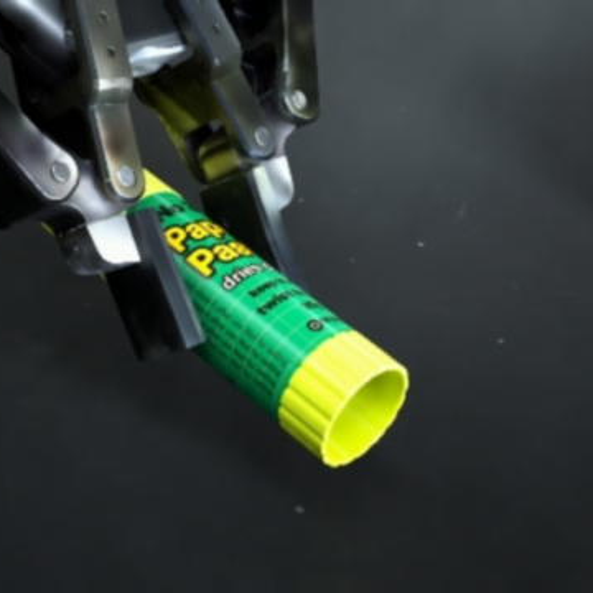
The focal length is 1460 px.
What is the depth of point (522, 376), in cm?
45.5
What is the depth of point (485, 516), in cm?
39.7
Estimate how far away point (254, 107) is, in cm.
38.6
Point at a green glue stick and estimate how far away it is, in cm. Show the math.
Position in the image: (312, 350)
Endpoints: (217, 370), (287, 280)
Size in pixels = sqrt((287 - 217)^2 + (370 - 280)^2) = 114 px
Actual size: about 2.9 cm
Depth = focal length * actual size / size in pixels = 1460 * 2.9 / 114 = 37.1 cm
